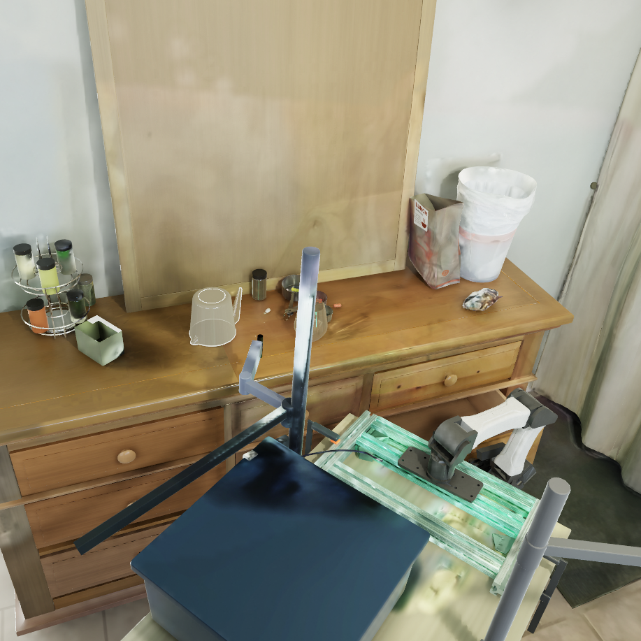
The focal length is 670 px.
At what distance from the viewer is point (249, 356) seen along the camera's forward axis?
5.192ft

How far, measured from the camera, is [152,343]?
1828 mm

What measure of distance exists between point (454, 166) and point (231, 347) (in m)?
0.983

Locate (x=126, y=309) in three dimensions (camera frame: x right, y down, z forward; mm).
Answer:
(-559, -32, 1934)

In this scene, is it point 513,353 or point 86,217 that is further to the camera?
point 513,353

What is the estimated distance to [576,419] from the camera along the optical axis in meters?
2.964

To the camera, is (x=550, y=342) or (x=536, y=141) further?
(x=550, y=342)

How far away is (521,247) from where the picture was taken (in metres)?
2.557

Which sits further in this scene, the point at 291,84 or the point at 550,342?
the point at 550,342

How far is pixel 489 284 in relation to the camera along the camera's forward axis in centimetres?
218.7

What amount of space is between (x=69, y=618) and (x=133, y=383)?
0.857m

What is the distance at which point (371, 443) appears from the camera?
165.7 cm

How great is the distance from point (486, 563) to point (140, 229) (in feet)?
3.945

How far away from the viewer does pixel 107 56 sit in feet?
5.161

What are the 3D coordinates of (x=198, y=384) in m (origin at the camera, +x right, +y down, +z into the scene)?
(-0.310, 0.163, 1.704)

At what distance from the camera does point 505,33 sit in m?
2.007

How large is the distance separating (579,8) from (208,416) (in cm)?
166.1
